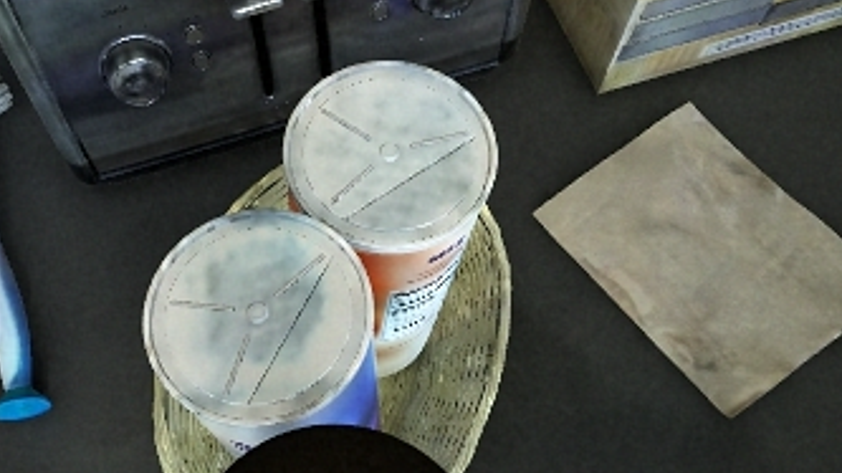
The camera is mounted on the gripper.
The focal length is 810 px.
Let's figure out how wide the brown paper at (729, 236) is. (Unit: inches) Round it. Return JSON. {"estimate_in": 6}
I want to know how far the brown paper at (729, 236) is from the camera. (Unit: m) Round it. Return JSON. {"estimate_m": 0.47}
